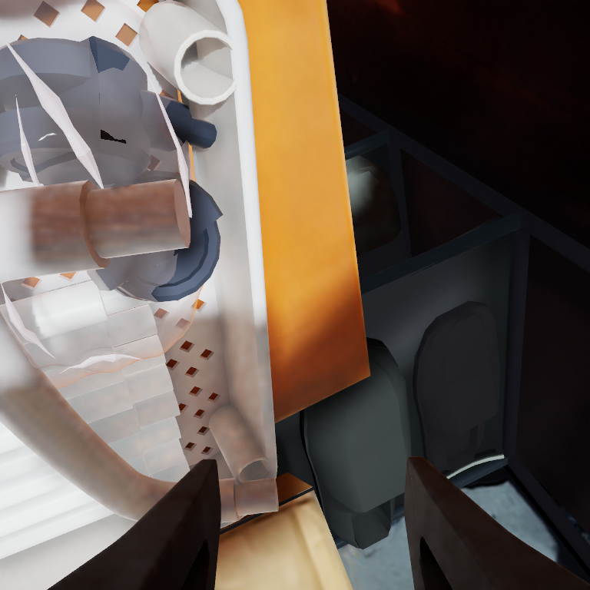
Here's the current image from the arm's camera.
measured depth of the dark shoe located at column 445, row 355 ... 437 millimeters.
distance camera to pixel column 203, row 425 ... 319 millimeters.
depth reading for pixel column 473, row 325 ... 432 millimeters.
